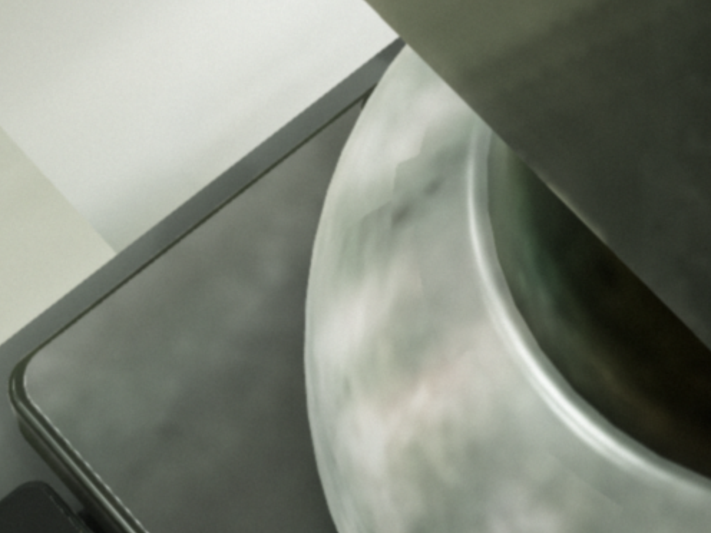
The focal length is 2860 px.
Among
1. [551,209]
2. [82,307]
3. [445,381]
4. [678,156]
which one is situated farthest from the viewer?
[82,307]

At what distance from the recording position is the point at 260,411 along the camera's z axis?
22.47 inches

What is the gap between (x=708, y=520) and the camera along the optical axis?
17.57 inches

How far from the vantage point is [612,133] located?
216 millimetres

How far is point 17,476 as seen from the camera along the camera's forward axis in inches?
23.23

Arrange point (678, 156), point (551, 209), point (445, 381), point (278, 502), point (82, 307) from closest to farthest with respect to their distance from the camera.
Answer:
1. point (678, 156)
2. point (551, 209)
3. point (445, 381)
4. point (278, 502)
5. point (82, 307)

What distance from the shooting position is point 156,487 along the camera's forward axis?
565 millimetres

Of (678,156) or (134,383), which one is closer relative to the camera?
(678,156)

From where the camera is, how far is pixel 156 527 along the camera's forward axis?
1.842 ft

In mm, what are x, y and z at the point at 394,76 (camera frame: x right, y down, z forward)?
(7, -34, 505)

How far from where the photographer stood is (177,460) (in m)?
0.567

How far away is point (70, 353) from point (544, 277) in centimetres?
16.0

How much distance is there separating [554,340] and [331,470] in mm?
73

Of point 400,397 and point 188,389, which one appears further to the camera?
point 188,389

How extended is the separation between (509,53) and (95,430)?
0.356 m

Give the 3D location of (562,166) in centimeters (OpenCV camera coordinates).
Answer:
(1.7, -0.8, 22.9)

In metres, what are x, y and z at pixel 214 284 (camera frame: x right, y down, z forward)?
(-0.029, 0.004, 0.582)

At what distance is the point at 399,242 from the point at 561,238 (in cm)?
4.8

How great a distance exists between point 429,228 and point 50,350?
0.130 m

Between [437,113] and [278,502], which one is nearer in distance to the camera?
[437,113]

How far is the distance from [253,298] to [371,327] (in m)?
0.103

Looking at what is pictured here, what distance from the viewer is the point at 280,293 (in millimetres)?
581

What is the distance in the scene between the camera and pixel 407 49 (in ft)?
1.677
